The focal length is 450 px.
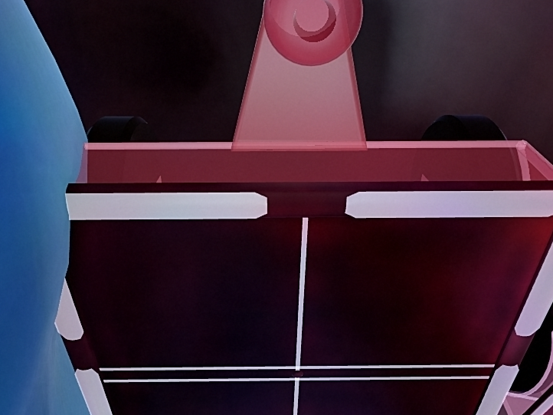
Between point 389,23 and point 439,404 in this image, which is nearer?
point 439,404

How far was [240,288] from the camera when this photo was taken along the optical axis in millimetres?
66

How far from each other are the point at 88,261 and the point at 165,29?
0.09 metres

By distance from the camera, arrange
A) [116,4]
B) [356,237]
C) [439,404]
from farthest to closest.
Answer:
1. [116,4]
2. [439,404]
3. [356,237]

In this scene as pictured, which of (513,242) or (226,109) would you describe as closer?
(513,242)

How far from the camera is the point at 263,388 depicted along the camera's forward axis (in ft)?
0.26

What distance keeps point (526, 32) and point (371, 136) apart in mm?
53

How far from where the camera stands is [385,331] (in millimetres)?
71

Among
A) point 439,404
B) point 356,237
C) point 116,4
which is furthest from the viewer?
point 116,4

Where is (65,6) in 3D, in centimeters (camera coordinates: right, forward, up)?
(-6.1, 13.0, 5.8)

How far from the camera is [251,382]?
7.8cm

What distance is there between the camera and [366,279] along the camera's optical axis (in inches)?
2.56

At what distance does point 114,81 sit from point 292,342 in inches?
4.25

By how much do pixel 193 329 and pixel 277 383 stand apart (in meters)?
0.02

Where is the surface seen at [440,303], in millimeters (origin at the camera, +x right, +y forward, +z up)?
(25, 68, -14)

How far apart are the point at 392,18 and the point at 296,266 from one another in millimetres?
98

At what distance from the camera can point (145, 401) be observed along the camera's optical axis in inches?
3.18

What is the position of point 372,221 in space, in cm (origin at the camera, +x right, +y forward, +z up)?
(1.3, 5.9, -0.2)

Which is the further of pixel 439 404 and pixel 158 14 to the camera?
pixel 158 14

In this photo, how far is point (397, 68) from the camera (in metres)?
0.14

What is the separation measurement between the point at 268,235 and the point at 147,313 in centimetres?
2.4

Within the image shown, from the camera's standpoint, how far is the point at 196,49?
0.14 m

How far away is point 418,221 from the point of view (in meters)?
0.06
